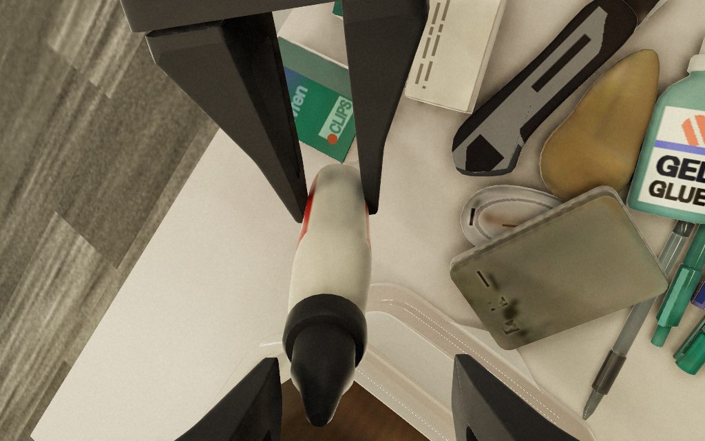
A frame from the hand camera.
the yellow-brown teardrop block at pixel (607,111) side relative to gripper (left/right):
right
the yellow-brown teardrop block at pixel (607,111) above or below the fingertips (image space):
above
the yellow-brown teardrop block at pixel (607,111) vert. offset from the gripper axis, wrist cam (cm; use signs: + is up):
1.2
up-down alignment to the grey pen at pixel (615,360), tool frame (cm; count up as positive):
-12.9
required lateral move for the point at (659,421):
right
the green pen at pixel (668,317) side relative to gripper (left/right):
right
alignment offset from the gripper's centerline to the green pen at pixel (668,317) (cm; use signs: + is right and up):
(17.9, -9.7)
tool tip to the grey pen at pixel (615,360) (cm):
25.8
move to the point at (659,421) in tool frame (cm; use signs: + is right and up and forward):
(18.6, -16.8, 14.9)
